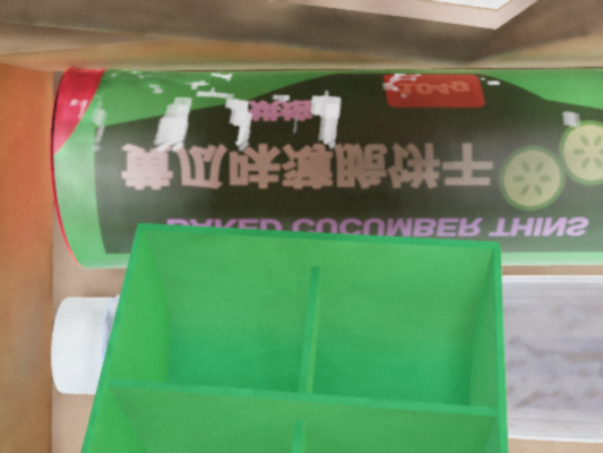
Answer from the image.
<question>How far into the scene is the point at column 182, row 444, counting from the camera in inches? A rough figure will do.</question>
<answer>6 inches</answer>
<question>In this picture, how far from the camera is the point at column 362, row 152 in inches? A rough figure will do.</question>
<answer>10 inches</answer>
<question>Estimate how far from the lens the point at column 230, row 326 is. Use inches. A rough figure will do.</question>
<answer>7 inches</answer>
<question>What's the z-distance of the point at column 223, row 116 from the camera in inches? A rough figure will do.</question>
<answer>10 inches</answer>
